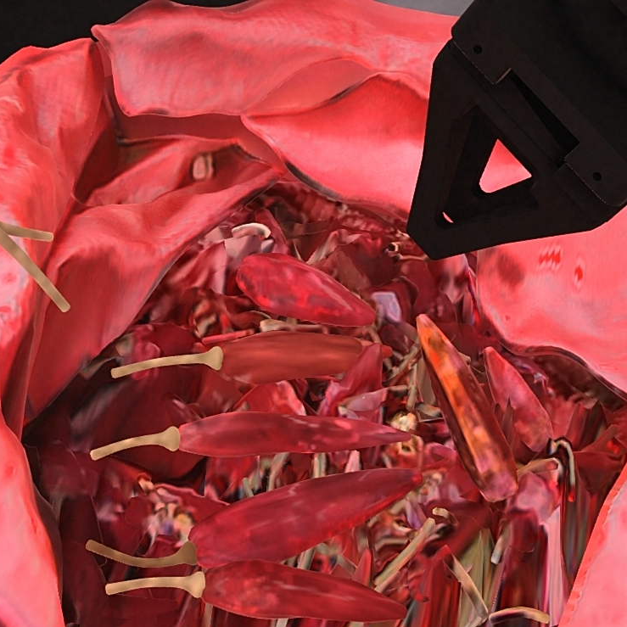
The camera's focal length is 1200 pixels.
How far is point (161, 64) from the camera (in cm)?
56.8
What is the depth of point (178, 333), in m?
0.545
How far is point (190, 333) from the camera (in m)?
0.553
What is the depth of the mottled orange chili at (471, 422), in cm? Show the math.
Real span ≈ 9.1 cm
Edge pixels: (422, 313), (505, 498)
Span in pixels = √((505 − 422)² + (498 − 313)²) = 203 px
Depth = focal length × real span / span in pixels = 1200 × 9.1 / 203 = 53.8 cm
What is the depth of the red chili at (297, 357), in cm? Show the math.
Real span ≈ 2.1 cm
Edge pixels: (294, 331), (300, 378)
Span in pixels = √((300 − 294)² + (378 − 331)²) = 47 px
Depth = focal length × real span / span in pixels = 1200 × 2.1 / 47 = 53.6 cm
